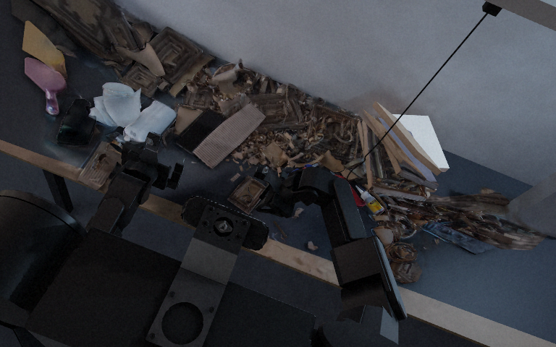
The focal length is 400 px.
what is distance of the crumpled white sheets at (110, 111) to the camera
42.4 inches.
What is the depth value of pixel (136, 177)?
34.2 inches.
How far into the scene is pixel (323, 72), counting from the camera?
50.6 inches.
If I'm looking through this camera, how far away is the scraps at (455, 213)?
49.0 inches.
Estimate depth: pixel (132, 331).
14.8 inches.
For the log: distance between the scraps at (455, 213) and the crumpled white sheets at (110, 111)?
41.8 inches.
